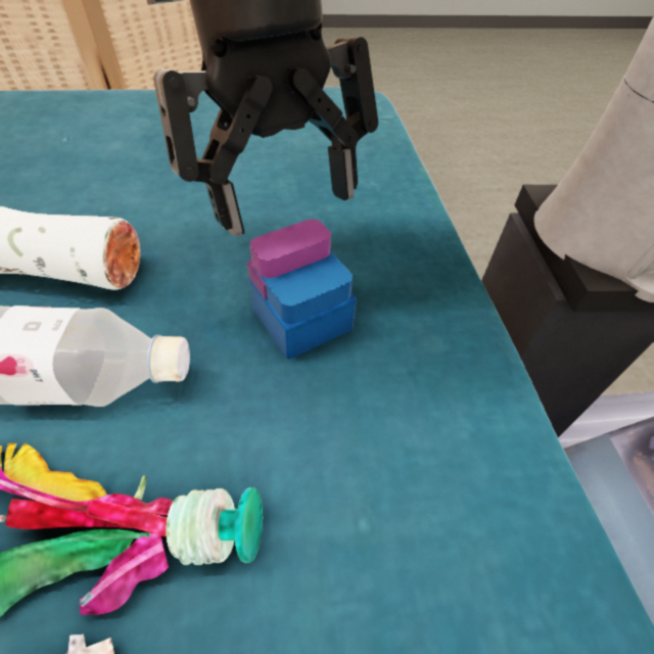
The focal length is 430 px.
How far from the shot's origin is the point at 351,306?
350 millimetres

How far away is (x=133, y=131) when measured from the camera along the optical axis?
23.30 inches

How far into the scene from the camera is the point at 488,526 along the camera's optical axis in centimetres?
27.6

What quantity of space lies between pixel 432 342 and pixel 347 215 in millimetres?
192

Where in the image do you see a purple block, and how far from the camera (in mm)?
(285,243), 328 mm

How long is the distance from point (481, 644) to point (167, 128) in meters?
0.344

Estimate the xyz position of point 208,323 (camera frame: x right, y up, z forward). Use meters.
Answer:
(-0.103, 0.003, 0.377)

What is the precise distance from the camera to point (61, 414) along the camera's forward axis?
12.46 inches

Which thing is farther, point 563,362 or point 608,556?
point 563,362

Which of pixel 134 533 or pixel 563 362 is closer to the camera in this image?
pixel 134 533

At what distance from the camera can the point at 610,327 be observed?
1.472 feet

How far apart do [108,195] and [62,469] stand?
1.072 ft

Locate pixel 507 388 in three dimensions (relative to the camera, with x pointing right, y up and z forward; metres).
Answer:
(0.144, -0.049, 0.344)

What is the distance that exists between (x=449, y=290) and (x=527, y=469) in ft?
0.577

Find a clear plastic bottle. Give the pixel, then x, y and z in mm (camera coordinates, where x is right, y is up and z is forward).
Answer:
(76, 346), at (-163, -13, 281)

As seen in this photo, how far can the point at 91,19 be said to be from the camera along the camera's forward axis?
76.4 cm

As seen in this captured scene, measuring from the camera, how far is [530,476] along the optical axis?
29.8 centimetres

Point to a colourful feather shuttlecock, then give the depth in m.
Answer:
[215,532], 0.242 m

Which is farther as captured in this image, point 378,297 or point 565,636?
point 378,297

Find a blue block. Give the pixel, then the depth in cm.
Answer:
(296,318), 32.5 cm

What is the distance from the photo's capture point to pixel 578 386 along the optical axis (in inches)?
21.20

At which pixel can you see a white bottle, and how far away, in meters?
[24,247], 0.359 meters
